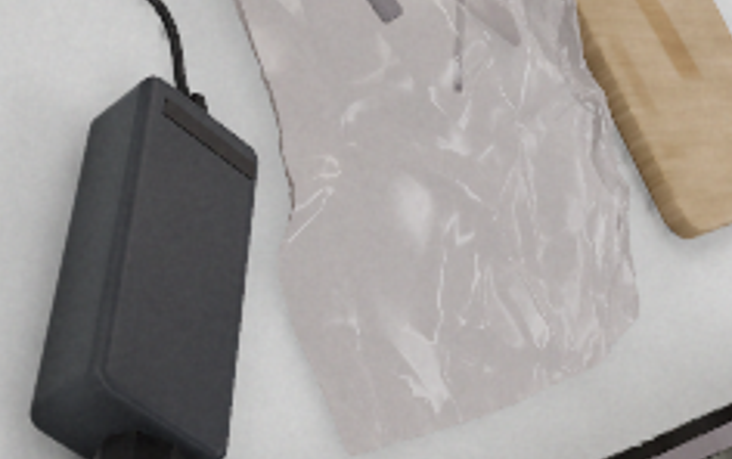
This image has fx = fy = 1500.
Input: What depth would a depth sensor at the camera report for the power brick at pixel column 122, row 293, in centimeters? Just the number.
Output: 37.8
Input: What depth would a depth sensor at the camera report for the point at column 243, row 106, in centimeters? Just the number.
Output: 49.7
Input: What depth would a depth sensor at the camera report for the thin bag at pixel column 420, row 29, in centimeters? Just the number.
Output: 50.1
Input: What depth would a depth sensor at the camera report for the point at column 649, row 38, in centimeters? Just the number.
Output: 73.7
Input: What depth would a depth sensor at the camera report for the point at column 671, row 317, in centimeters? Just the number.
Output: 64.5
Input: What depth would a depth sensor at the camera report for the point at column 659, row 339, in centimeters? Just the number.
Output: 62.8
